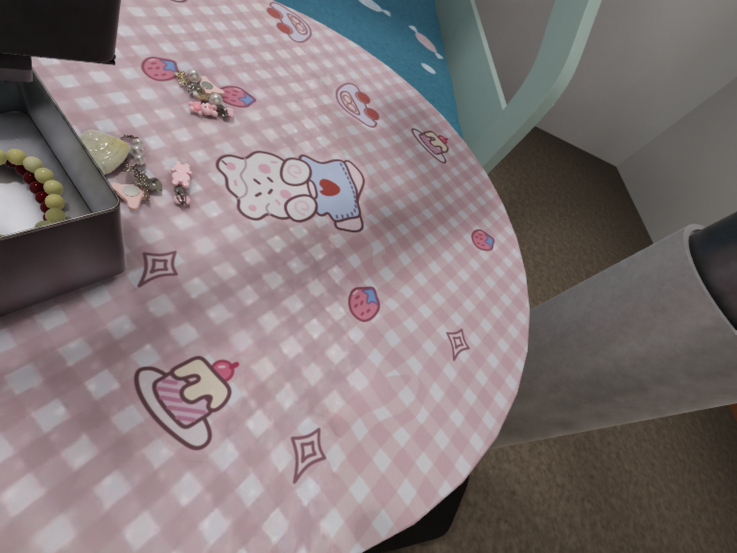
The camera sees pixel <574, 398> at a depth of 0.46 m.
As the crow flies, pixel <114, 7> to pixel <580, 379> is 0.51 m.
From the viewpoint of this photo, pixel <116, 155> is 0.28 m away.
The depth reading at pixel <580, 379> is 0.44 m.
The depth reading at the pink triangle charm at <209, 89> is 0.35 m.
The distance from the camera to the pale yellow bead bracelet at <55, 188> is 0.24 m.
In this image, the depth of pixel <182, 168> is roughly 0.30 m.
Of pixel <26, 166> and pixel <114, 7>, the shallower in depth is pixel <114, 7>.
